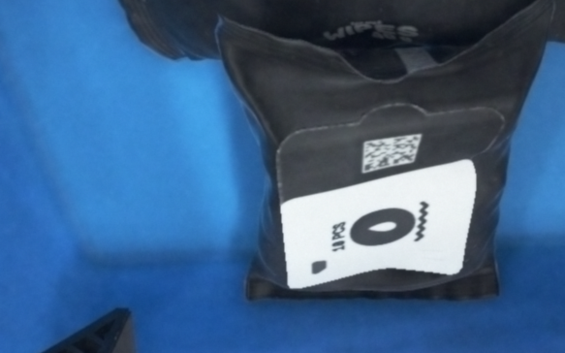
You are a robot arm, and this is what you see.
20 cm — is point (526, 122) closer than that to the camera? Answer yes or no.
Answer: No
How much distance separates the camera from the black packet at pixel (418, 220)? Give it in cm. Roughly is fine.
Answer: Around 23 cm
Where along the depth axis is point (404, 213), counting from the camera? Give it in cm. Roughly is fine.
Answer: Around 23 cm
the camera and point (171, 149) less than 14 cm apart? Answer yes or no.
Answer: No
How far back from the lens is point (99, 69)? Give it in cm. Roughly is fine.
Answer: Around 24 cm
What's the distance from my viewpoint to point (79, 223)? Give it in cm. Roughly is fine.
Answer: Around 29 cm
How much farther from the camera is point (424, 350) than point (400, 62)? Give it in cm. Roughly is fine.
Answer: Around 8 cm
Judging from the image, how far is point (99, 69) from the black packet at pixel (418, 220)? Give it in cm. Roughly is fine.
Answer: Around 10 cm
